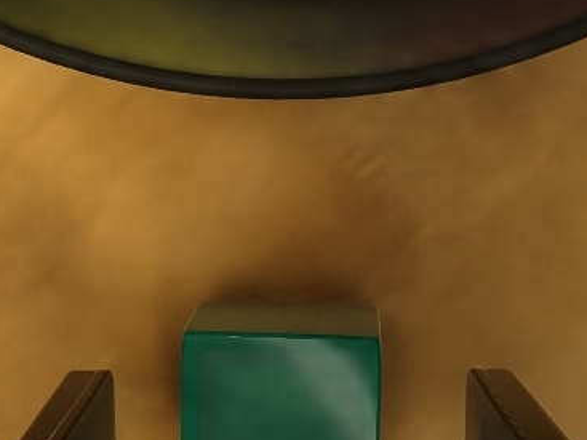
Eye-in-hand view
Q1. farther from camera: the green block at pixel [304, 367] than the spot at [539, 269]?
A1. no

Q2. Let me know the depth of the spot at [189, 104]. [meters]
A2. 0.166 meters

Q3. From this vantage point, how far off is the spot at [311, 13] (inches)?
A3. 5.4 inches

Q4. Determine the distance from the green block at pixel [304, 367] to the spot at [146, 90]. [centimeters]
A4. 5.9 centimeters

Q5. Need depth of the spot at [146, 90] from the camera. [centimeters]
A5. 16.6 centimeters

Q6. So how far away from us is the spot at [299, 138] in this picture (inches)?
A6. 6.6 inches

